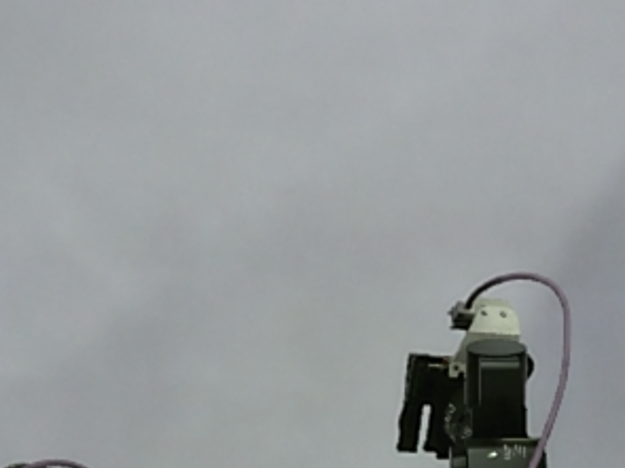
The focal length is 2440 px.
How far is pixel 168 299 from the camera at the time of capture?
10.199ft

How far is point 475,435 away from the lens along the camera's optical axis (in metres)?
2.241

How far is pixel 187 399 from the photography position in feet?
10.319

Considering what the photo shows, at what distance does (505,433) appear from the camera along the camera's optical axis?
2241 millimetres

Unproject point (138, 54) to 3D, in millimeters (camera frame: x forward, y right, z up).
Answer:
(3020, -215, 223)

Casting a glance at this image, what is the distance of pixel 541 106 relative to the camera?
298.6 cm

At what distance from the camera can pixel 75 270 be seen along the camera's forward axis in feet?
10.206

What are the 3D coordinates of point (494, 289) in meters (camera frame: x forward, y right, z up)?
(3.058, 0.228, -0.069)

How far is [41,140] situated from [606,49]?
0.713m

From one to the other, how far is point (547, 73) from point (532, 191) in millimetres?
150

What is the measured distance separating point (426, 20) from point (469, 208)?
243mm

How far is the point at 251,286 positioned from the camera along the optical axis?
3092mm

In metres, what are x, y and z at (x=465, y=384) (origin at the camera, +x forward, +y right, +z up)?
(2.355, 0.147, -0.145)

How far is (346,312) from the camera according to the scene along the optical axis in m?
3.088

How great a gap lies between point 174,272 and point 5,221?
8.91 inches

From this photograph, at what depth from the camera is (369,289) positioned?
3.076 m
